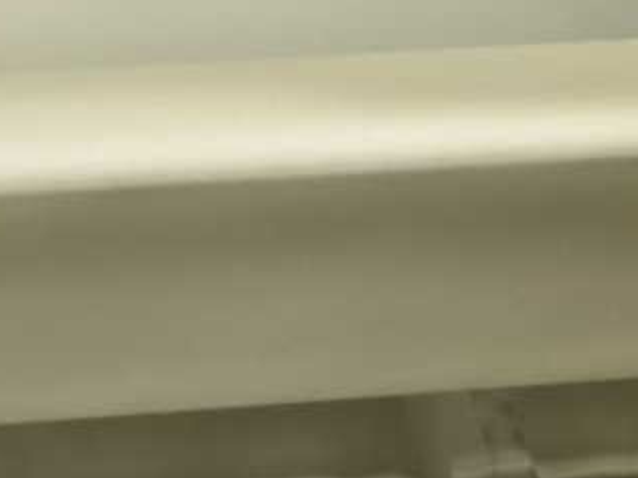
Depth-wise, how much farther is the spot at (51,450) than the spot at (128,266)? In centimeters, please.
Answer: About 22cm
How do the spot at (414,114) and the spot at (75,444) compare, which is closer to the camera?
Answer: The spot at (414,114)
I want to know how far the spot at (509,442) is from the camera. In centimeters, please.
Answer: About 26cm
How far from the camera would you say the spot at (636,282) is? In centimeters, please.
Answer: About 10cm
distance from camera to the spot at (144,476)? In centimeters, please.
Answer: About 30cm
How far off is the spot at (75,444) from the spot at (636,282)? In centimeters, please.
Answer: About 22cm
